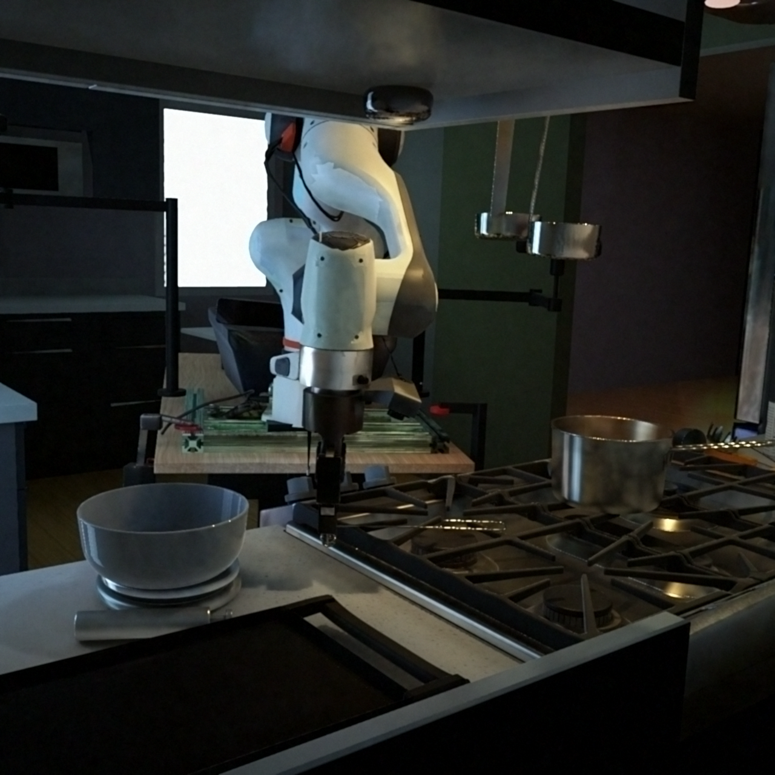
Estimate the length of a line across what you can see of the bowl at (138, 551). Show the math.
Physical size: about 16.3 cm
Edge pixels: (80, 536), (244, 536)
Size in the image = 244 - 80 = 164 px
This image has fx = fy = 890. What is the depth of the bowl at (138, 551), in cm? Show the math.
Depth = focal length * physical size / size in the image = 890 * 16.3 / 164 = 88.5 cm
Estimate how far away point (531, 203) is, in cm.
82.7
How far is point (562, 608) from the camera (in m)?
0.97
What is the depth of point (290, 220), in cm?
167.5
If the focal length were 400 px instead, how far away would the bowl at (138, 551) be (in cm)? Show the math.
Depth = focal length * physical size / size in the image = 400 * 16.3 / 164 = 39.8 cm
